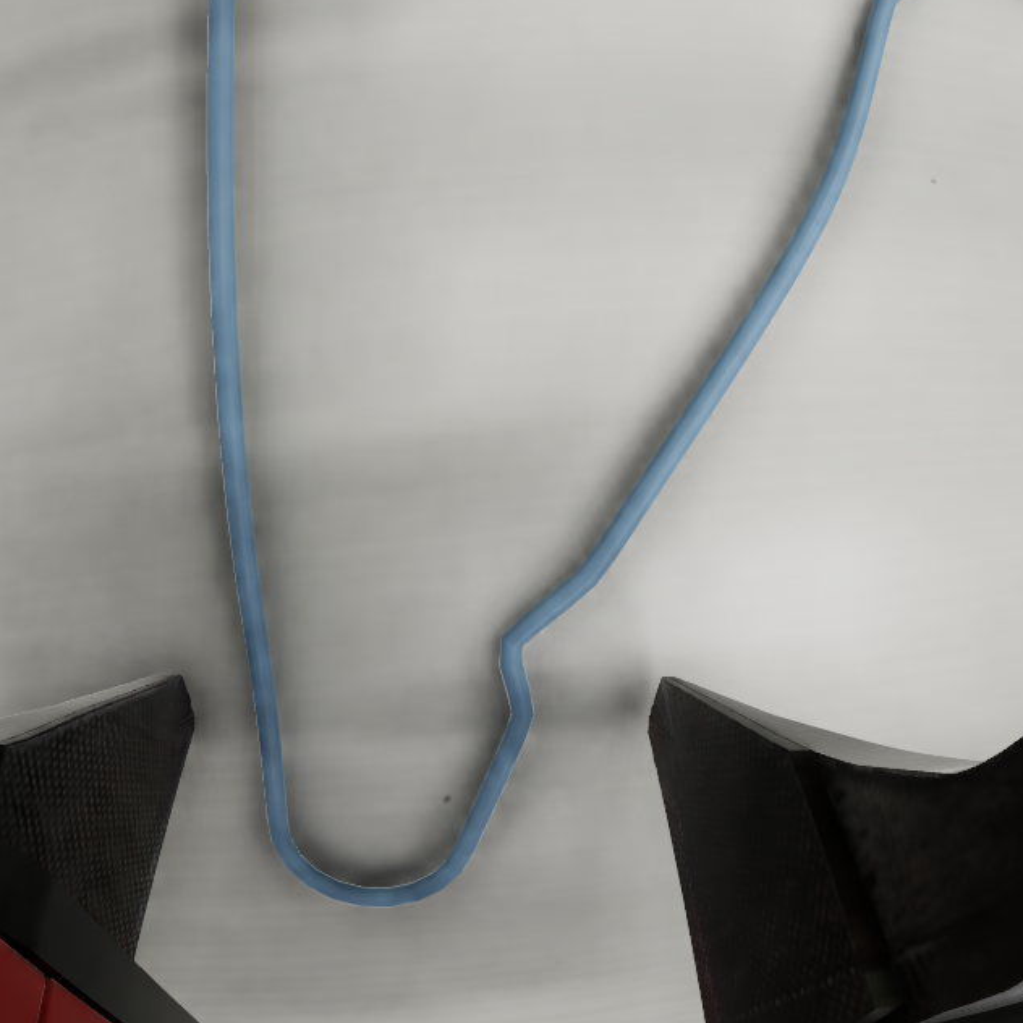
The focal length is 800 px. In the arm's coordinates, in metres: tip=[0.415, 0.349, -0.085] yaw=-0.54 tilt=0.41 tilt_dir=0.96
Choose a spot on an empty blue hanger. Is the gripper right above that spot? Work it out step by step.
Empty blue hanger: pixel (646, 483)
Spot straight below the gripper: (415, 653)
Gap right in the image: about 0.038 m
Gap up in the image: about 0.033 m
Image right, in the arm's axes = (cos(yaw), sin(yaw)) = (cos(-0.54), sin(-0.54)) = (0.858, -0.514)
Image up, in the arm's axes = (-sin(yaw), cos(yaw)) = (0.514, 0.858)
Move = gap right * image right + gap up * image up = 0.038 * (0.858, -0.514) + 0.033 * (0.514, 0.858) = (0.050, 0.009) m
Goal = tip + move = (0.415, 0.349) + (0.050, 0.009) = (0.465, 0.358) m
Length of the move = sqrt(0.050^2 + 0.009^2) = 0.051 m
Lined up (within 0.02 m)? 0.051 >= 0.02, so no
